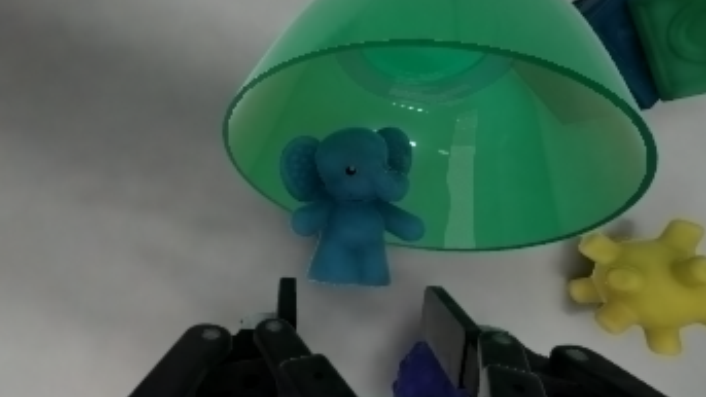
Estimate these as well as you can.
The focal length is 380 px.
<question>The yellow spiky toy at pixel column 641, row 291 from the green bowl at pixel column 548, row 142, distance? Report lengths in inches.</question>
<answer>Around 4.2 inches</answer>
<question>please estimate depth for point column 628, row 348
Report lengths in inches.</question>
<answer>Around 11.8 inches</answer>
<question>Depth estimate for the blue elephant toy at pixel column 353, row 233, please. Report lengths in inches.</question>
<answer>Around 7.8 inches</answer>
